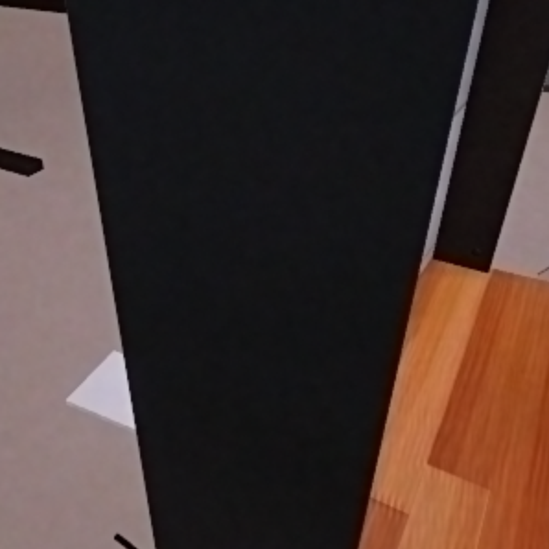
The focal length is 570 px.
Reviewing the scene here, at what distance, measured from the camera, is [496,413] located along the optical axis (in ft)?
1.071

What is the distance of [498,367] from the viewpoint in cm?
35.6

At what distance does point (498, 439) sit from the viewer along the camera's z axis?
1.023 ft

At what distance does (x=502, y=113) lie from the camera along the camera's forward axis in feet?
1.234

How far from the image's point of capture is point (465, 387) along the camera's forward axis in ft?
1.120

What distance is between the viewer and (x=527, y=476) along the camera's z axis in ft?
0.965

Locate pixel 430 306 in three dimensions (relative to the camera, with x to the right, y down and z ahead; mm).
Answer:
(105, 22, 403)

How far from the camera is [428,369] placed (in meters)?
0.353

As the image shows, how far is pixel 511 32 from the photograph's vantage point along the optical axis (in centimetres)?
35.0

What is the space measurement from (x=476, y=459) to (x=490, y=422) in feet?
0.094

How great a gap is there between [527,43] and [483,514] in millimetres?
265

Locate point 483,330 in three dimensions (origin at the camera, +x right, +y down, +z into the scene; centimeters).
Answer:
(13.4, 3.6, 38.4)

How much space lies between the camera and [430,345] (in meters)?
0.370

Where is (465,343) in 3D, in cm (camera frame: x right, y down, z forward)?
(11.9, 4.4, 37.3)
